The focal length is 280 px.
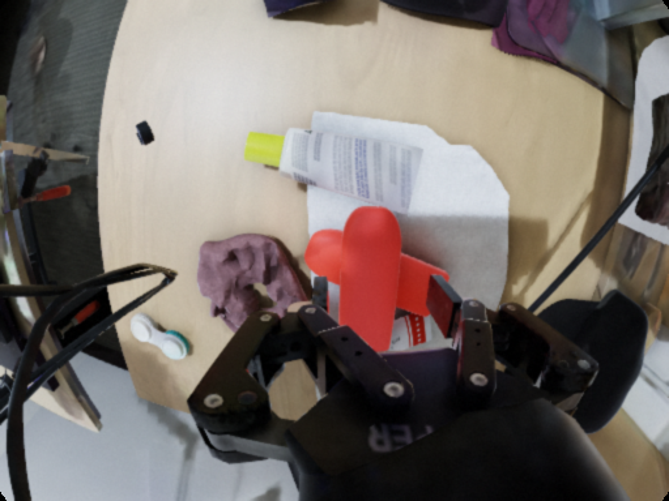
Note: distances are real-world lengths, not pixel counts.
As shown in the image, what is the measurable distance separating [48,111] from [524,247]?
184.2cm

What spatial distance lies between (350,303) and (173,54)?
0.247 m

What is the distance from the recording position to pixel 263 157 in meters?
0.172

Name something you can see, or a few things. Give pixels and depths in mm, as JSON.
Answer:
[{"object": "red case", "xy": [365, 227], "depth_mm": 171}, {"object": "maroon cloth", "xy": [549, 12], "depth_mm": 141}, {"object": "purple scrunchie", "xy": [220, 261], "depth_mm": 197}, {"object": "white tube", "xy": [370, 171], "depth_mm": 188}]

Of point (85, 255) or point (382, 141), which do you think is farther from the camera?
point (85, 255)

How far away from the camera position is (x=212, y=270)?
20.5 cm

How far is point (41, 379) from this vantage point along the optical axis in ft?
0.200

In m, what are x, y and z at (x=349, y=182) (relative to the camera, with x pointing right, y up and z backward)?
(0.010, 0.046, -0.188)

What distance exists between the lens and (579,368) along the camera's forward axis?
0.068 metres

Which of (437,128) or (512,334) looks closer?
(512,334)

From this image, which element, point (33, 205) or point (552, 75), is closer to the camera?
point (552, 75)

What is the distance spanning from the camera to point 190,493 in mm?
642

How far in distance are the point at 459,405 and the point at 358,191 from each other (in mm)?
153

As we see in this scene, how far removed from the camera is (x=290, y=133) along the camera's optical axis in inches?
6.61

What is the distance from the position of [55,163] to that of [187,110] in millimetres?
1463

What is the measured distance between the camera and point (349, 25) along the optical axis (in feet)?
0.553

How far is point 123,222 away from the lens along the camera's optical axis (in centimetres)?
21.2

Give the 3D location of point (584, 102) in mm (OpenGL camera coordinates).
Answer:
(253, 150, -179)
